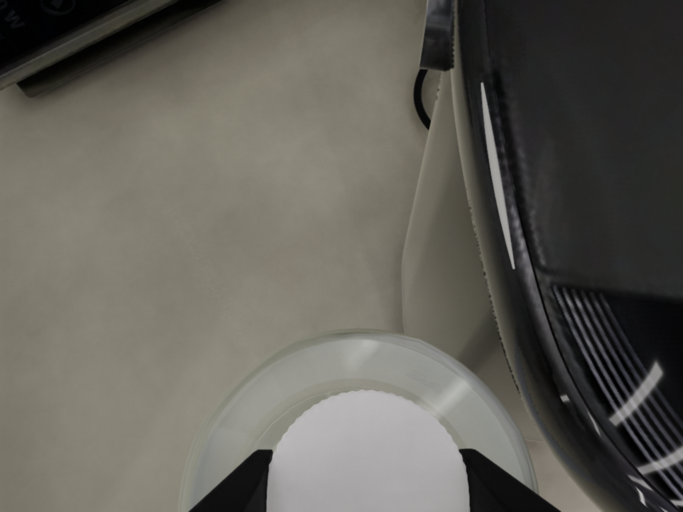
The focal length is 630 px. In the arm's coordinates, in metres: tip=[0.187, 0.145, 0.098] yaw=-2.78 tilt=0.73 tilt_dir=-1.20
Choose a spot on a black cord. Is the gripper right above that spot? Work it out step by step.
Black cord: pixel (425, 120)
Where the gripper would land: (362, 486)
Offset right in the image ≈ 0.056 m
Offset up in the image ≈ 0.273 m
Image right, in the arm's axes = (cos(yaw), sin(yaw)) = (cos(-2.78), sin(-2.78)) = (-0.935, -0.354)
Image up, in the arm's axes = (-sin(yaw), cos(yaw)) = (0.354, -0.935)
Move = offset right · image right + offset up · image up = 0.056 · (-0.935, -0.354) + 0.273 · (0.354, -0.935) = (0.044, -0.275) m
Target = tip + move = (0.187, 0.145) + (0.044, -0.275) = (0.231, -0.130) m
Length of the move = √(0.044² + (-0.275)²) = 0.278 m
Lined up (within 0.02 m)? 0.278 ≥ 0.02, so no
